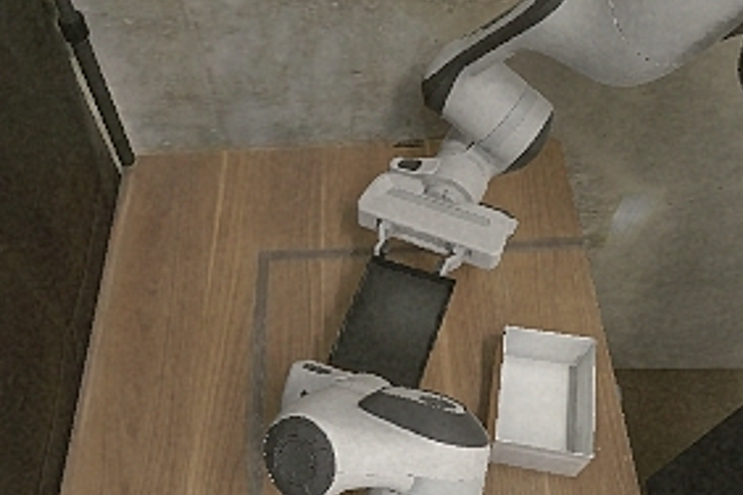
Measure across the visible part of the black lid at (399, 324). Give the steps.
Physical span: about 11.6 cm
Edge pixels: (350, 308), (437, 338)
Apparent span = sqrt((437 - 350)^2 + (338 - 308)^2) = 92 px
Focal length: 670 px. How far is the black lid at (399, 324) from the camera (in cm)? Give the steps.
Depth = focal length * physical span / apparent span = 670 * 11.6 / 92 = 84.5 cm
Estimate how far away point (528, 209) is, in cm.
103.4
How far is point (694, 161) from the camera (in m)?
1.150
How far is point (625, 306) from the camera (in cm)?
155.9
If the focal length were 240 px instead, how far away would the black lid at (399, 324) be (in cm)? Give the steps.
Depth = focal length * physical span / apparent span = 240 * 11.6 / 92 = 30.3 cm
